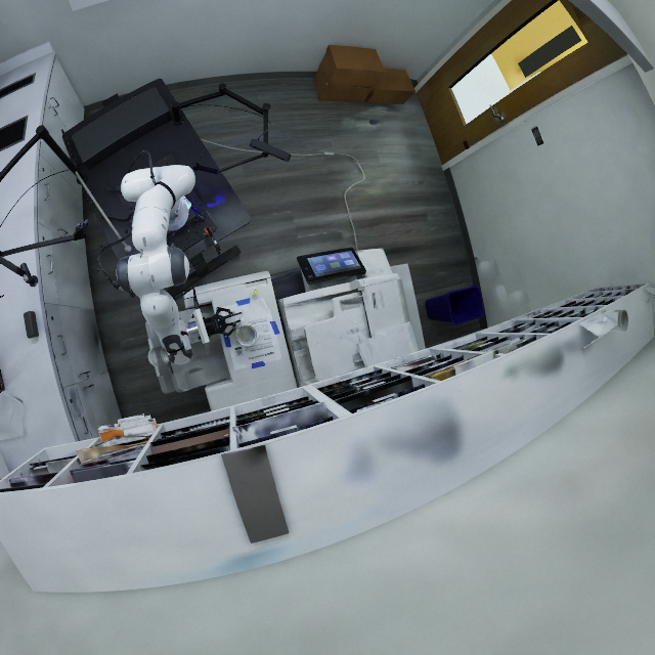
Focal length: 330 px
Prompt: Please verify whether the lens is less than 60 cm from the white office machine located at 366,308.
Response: no

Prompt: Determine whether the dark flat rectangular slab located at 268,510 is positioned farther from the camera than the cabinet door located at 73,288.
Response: no

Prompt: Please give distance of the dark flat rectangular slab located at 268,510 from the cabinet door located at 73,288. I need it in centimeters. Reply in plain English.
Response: A string stretched from the dark flat rectangular slab located at 268,510 to the cabinet door located at 73,288 would measure 191 cm.

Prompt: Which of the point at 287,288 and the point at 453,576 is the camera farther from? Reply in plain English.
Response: Between the point at 453,576 and the point at 287,288, the one that lies farther from the camera is the point at 287,288.

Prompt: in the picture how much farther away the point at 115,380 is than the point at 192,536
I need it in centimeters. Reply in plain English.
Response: The additional distance from the camera to the point at 115,380, beyond the point at 192,536, is 149 cm.

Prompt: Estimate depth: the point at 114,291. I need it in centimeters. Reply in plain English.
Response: From the lens, the point at 114,291 is about 208 cm away.

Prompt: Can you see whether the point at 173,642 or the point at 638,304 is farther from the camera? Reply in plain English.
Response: For the point at 173,642 versus the point at 638,304, the deeper object is the point at 638,304.

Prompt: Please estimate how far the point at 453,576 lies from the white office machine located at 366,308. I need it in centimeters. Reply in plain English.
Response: The estimated distance from the white office machine located at 366,308 to the point at 453,576 is 111 cm.

